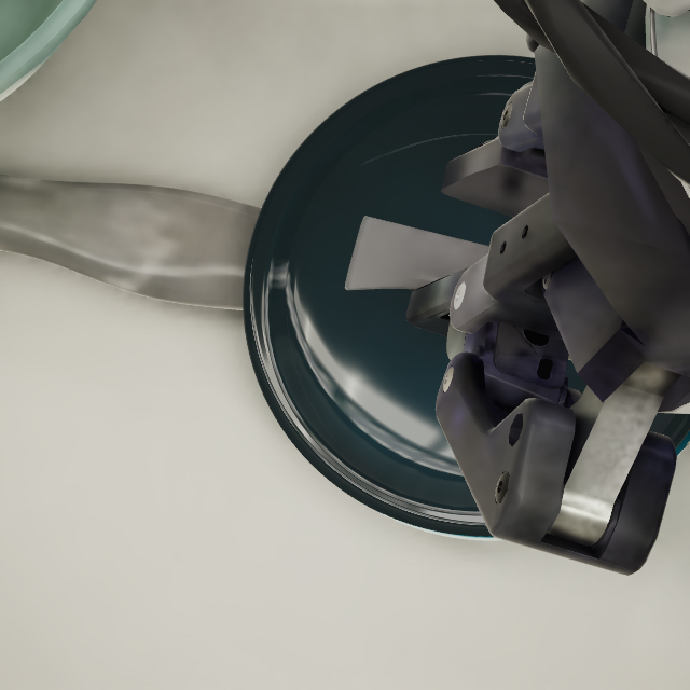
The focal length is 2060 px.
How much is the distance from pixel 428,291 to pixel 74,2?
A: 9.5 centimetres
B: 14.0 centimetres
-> A: 9.5 centimetres
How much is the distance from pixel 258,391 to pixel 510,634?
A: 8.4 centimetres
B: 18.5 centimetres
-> A: 8.4 centimetres
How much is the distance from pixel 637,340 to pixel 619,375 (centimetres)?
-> 1.0 centimetres.
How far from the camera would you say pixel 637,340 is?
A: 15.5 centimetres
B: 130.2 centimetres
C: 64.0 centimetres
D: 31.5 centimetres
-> D: 31.5 centimetres
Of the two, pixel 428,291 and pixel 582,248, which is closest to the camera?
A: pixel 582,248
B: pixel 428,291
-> A: pixel 582,248
